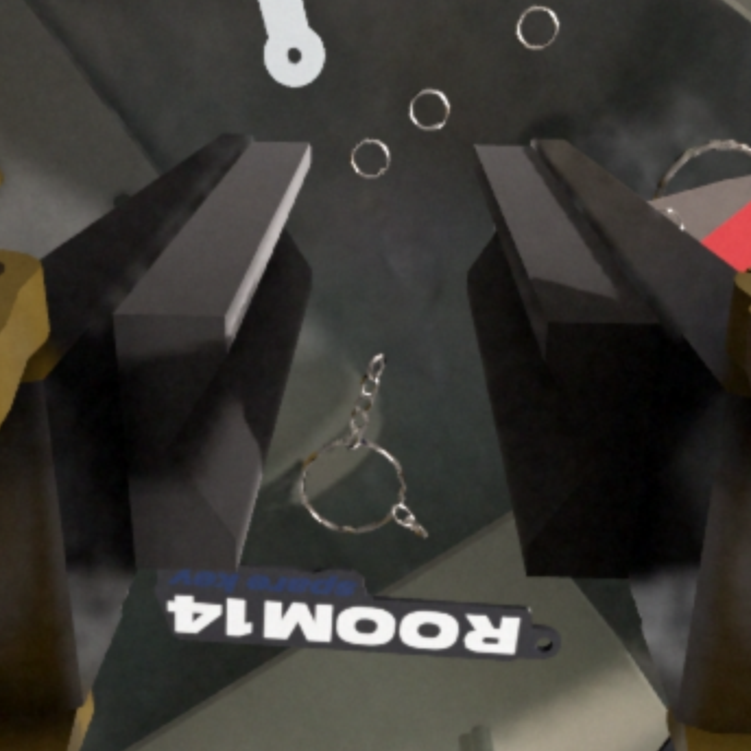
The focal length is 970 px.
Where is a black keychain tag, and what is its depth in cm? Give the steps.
Position in the image: (343, 601)
Edges: (157, 596), (532, 621)
Size in the image = sqrt((532 - 157)**2 + (621 - 596)**2) = 376 px
True size ~ 9.1 cm
Depth = focal length * true size / size in the image = 970 * 9.1 / 376 = 23.5 cm
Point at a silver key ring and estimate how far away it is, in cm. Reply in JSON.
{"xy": [402, 487], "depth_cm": 22.3}
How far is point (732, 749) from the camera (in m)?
0.06
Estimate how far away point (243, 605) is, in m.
0.23
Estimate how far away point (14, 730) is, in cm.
5.9
